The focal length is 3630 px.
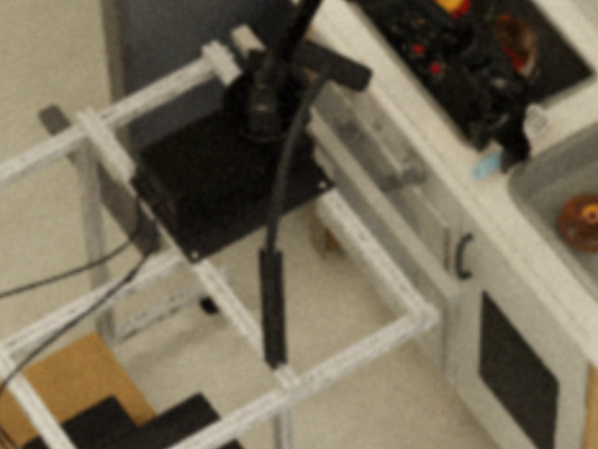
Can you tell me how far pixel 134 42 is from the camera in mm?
4543

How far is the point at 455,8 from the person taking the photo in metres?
4.447

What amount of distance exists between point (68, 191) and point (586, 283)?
3.250 feet

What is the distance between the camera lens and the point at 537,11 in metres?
4.447

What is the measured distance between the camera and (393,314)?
4.839 meters

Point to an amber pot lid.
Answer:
[591,229]

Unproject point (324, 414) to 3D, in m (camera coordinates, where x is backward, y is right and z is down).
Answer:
(-4.754, 0.034, 0.249)

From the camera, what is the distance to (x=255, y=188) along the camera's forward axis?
4250 millimetres

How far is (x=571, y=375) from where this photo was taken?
4.263m

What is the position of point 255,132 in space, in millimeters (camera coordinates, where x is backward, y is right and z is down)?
(-4191, -50, -107)

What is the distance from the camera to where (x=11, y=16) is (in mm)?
5129

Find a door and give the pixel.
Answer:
(496,365)

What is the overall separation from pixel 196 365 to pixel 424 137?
0.643m

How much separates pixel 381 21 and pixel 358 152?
164mm

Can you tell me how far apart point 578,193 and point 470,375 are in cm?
32.8

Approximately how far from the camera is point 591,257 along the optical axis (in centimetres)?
432.7
